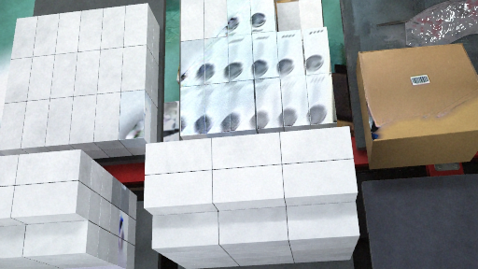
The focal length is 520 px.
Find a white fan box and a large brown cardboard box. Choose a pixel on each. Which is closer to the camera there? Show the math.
White fan box: pixel (318, 51), depth ≈ 138.3 cm
Large brown cardboard box: pixel (438, 106), depth ≈ 120.4 cm
Comparison: 120.4 < 138.3
Answer: large brown cardboard box
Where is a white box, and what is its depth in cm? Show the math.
Pixel: (143, 18)
Edges: (125, 28), (152, 29)
Span in pixels = √((152 - 125)² + (29 - 28)²) = 27 px
Real span ≈ 8.1 cm
Depth = focal length × real span / span in pixels = 520 × 8.1 / 27 = 156.0 cm
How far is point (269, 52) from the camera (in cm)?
139.8
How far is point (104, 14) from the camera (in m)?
1.52
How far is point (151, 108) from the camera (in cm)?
145.7
